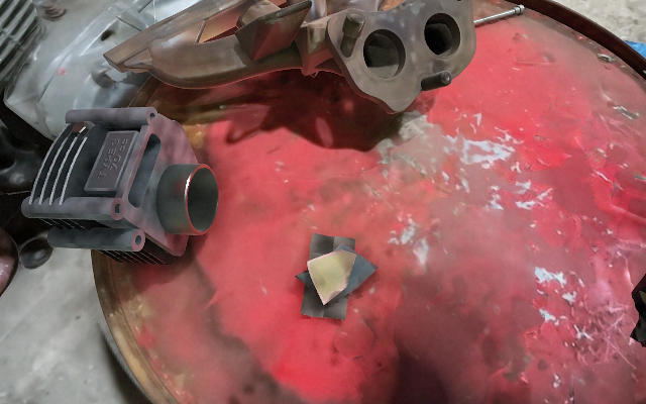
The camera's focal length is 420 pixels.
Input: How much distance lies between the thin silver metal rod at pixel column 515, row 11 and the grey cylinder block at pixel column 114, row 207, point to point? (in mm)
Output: 479 millimetres
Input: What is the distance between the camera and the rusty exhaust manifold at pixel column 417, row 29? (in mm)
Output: 340 millimetres
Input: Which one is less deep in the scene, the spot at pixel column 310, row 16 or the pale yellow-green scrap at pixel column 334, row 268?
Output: the pale yellow-green scrap at pixel column 334, row 268
